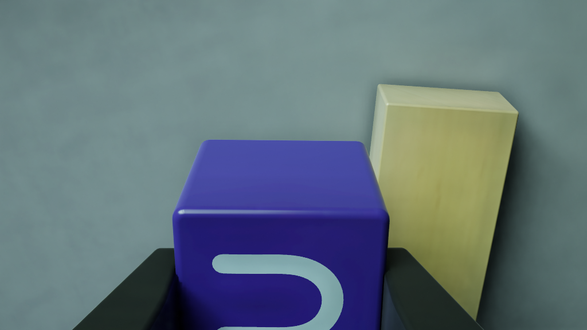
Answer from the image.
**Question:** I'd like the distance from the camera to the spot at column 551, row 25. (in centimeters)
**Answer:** About 14.2 cm.

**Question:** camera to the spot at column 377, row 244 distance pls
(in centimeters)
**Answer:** About 8.3 cm.

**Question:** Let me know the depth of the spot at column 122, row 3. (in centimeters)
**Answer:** About 14.0 cm.

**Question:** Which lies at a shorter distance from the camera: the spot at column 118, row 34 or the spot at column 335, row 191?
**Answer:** The spot at column 335, row 191.

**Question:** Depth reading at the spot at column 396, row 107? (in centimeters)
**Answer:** About 13.4 cm.

